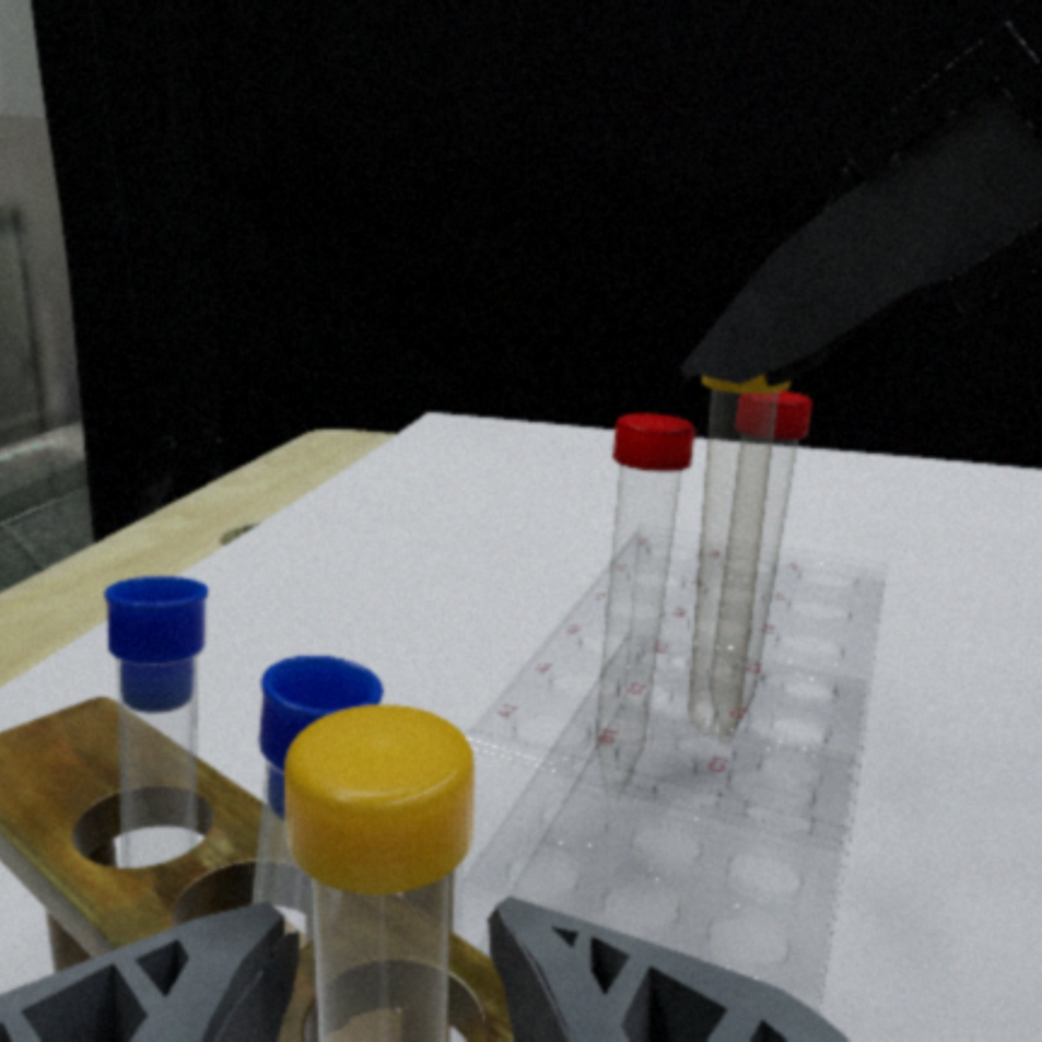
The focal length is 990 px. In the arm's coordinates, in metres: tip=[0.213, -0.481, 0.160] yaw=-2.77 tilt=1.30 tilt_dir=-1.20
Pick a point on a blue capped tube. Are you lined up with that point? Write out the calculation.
Blue capped tube: pixel (165, 782)
Going straight down, the gripper lands: below the image
Offset right in the image ≈ -0.038 m
Offset up in the image ≈ 0.046 m
Image right, in the arm's axes = (cos(yaw), sin(yaw)) = (cos(-2.77), sin(-2.77)) = (-0.932, -0.363)
Image up, in the arm's axes = (-sin(yaw), cos(yaw)) = (0.363, -0.932)
Move = offset right * image right + offset up * image up = -0.038 * (-0.932, -0.363) + 0.046 * (0.363, -0.932) = (0.052, -0.029) m
Goal = tip + move = (0.213, -0.481) + (0.052, -0.029) = (0.265, -0.510) m
Length of the move = sqrt(0.052^2 + (-0.029)^2) = 0.060 m
Lined up (within 0.02 m)? 0.060 >= 0.02, so no
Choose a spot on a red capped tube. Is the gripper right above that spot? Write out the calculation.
Red capped tube: pixel (637, 498)
Going straight down, the gripper lands: below the image
Offset right in the image ≈ 0.063 m
Offset up in the image ≈ 0.156 m
Image right, in the arm's axes = (cos(yaw), sin(yaw)) = (cos(-2.77), sin(-2.77)) = (-0.932, -0.363)
Image up, in the arm's axes = (-sin(yaw), cos(yaw)) = (0.363, -0.932)
Move = offset right * image right + offset up * image up = 0.063 * (-0.932, -0.363) + 0.156 * (0.363, -0.932) = (-0.002, -0.168) m
Goal = tip + move = (0.213, -0.481) + (-0.002, -0.168) = (0.211, -0.649) m
Length of the move = sqrt((-0.002)^2 + (-0.168)^2) = 0.168 m
Lined up (within 0.02 m)? 0.168 >= 0.02, so no
